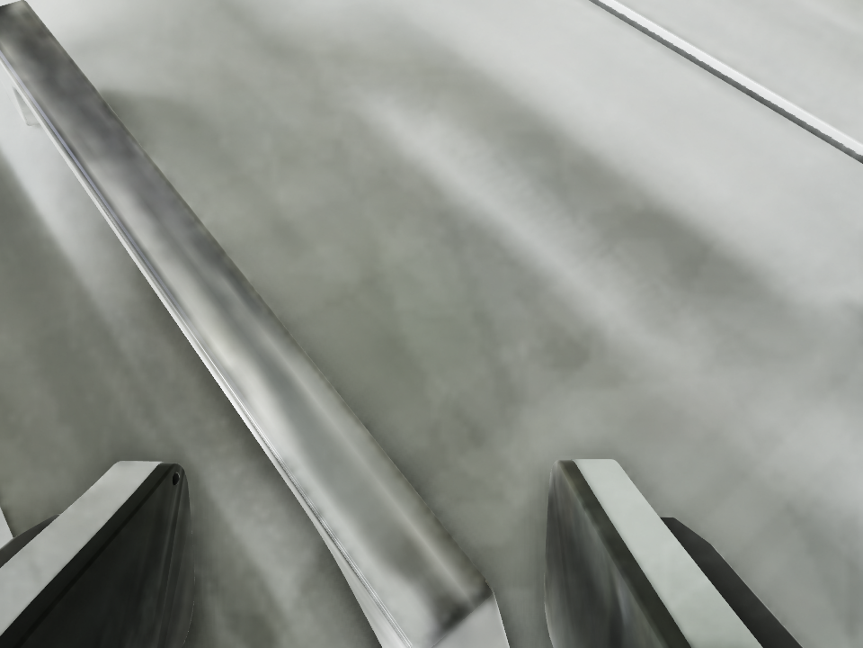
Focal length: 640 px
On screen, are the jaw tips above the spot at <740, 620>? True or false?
True.
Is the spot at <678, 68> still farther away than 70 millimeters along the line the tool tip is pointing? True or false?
true
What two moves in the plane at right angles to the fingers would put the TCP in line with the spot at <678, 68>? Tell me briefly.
Shift 80 millimeters right and 72 millimeters up.
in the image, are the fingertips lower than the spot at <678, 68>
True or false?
True.
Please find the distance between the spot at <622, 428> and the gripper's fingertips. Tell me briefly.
Close to 55 millimeters.
